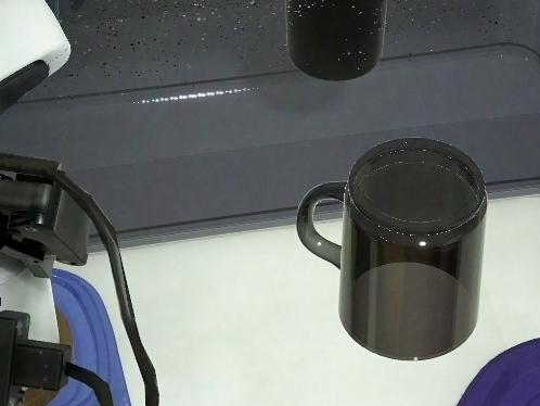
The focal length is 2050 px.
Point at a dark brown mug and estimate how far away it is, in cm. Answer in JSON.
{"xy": [412, 231], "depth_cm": 96.5}
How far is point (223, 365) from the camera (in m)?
1.020
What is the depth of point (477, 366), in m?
1.024
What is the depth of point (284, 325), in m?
1.041
